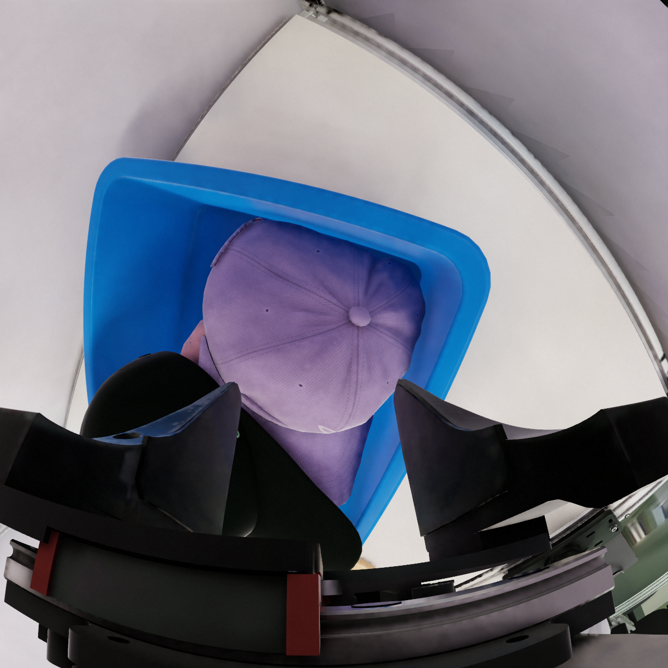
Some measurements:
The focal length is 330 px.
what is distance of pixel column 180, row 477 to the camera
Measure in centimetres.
about 7.8 cm

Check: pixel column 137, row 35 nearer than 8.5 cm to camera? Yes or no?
no

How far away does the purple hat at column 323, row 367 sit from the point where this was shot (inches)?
about 7.0 in

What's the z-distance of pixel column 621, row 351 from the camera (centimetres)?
about 27.1 cm

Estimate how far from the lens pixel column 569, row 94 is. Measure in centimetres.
about 16.0 cm

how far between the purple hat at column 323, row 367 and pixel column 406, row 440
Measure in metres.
about 0.065 m

